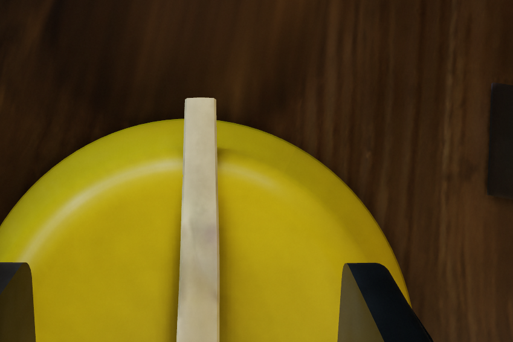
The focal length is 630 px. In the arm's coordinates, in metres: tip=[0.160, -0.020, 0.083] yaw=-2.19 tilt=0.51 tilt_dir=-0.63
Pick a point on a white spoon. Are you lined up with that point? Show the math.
White spoon: pixel (194, 279)
Where the gripper would land: (194, 304)
Error right in the image ≈ 0.000 m
Error up in the image ≈ 0.007 m
Image right, in the arm's axes = (cos(yaw), sin(yaw)) = (cos(-2.19), sin(-2.19)) = (-0.580, -0.814)
Image up, in the arm's axes = (-sin(yaw), cos(yaw)) = (0.814, -0.580)
Move = error right × image right + error up × image up = 0.000 × (-0.580, -0.814) + 0.007 × (0.814, -0.580) = (0.006, -0.004) m
Goal = tip + move = (0.160, -0.020) + (0.006, -0.004) = (0.166, -0.024) m
Distance to move = √(0.006² + (-0.004)²) = 0.007 m
Lined up (within 0.02 m)? 0.007 < 0.02, so yes
